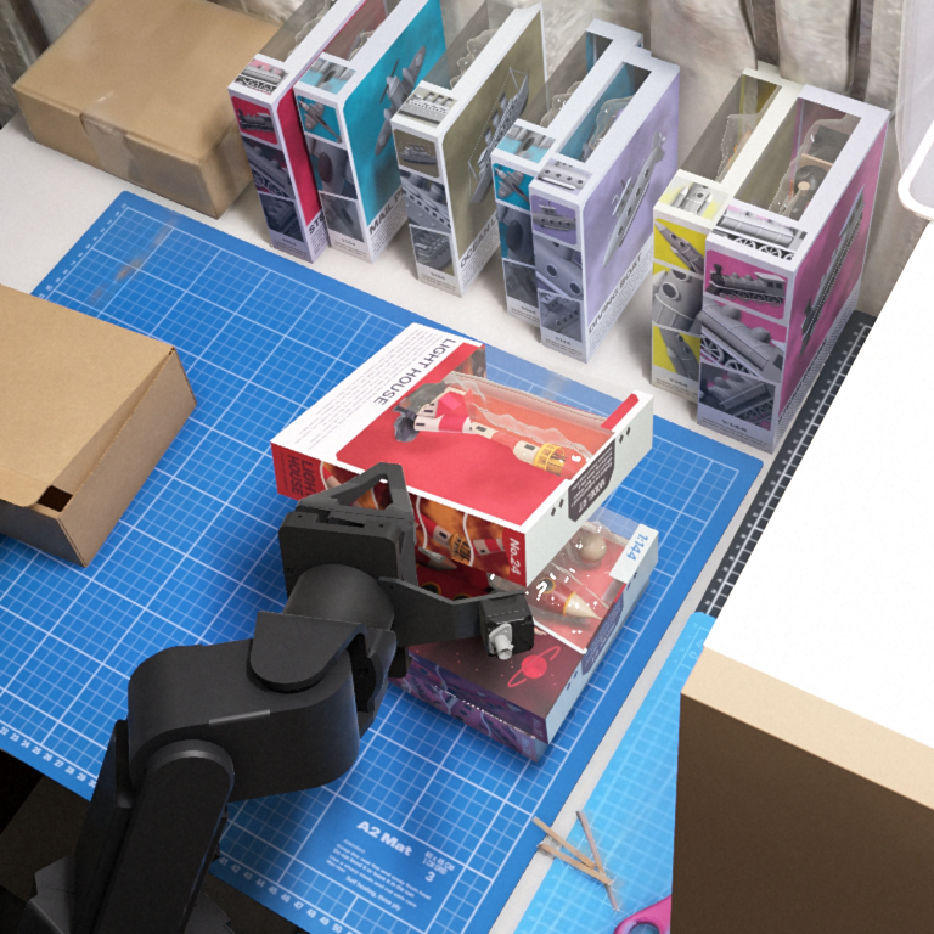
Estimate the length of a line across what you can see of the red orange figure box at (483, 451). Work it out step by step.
Physical size: about 18.6 cm
Edges: (328, 393), (606, 497)
Apparent size = sqrt((606 - 328)^2 + (497 - 393)^2) = 297 px
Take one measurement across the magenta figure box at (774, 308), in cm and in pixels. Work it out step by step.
Physical size: about 25.8 cm
Edges: (751, 446), (813, 86)
Apparent size = sqrt((813 - 751)^2 + (446 - 86)^2) = 365 px
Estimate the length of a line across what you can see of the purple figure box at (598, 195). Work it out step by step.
Physical size: about 23.3 cm
Edges: (558, 351), (637, 46)
Apparent size = sqrt((637 - 558)^2 + (351 - 46)^2) = 315 px
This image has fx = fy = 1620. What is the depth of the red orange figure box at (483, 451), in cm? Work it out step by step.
Distance from the camera = focal length * physical size / apparent size = 1620 * 18.6 / 297 = 101.5 cm
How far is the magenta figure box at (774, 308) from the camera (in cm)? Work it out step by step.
Distance from the camera = focal length * physical size / apparent size = 1620 * 25.8 / 365 = 114.5 cm
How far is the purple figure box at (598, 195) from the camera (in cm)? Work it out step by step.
Distance from the camera = focal length * physical size / apparent size = 1620 * 23.3 / 315 = 119.8 cm
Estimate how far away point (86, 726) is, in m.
1.110
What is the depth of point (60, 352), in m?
1.188
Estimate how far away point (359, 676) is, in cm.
83.9
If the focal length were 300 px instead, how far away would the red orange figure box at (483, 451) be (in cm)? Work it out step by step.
Distance from the camera = focal length * physical size / apparent size = 300 * 18.6 / 297 = 18.8 cm
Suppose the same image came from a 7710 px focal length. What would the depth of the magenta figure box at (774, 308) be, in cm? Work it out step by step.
Distance from the camera = focal length * physical size / apparent size = 7710 * 25.8 / 365 = 545.0 cm
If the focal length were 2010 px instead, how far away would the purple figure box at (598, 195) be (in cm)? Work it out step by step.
Distance from the camera = focal length * physical size / apparent size = 2010 * 23.3 / 315 = 148.7 cm
